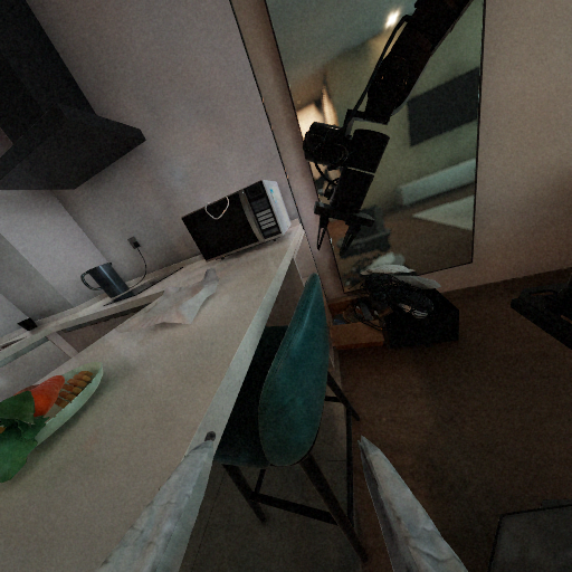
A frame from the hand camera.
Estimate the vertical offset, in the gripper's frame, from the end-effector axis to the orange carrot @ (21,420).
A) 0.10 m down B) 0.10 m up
A)
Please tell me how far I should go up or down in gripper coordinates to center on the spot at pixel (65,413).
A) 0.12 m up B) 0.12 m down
B)
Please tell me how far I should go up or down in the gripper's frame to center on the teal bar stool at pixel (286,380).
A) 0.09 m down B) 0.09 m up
A)
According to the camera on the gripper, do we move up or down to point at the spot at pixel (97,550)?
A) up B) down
B)
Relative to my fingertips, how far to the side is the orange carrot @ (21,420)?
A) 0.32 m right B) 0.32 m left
B)
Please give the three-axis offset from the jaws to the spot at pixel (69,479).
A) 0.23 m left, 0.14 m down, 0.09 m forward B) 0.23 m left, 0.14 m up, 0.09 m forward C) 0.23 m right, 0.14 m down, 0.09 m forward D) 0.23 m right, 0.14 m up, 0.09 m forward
A)
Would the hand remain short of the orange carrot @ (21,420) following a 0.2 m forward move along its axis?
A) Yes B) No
B)
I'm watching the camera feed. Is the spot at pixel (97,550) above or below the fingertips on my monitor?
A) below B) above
A)
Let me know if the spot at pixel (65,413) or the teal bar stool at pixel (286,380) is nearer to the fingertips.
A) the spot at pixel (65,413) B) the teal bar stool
B)
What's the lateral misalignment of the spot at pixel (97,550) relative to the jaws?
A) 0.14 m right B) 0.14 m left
B)
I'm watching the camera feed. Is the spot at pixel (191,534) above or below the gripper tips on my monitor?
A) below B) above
A)
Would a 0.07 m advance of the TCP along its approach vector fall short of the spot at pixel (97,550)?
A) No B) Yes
A)
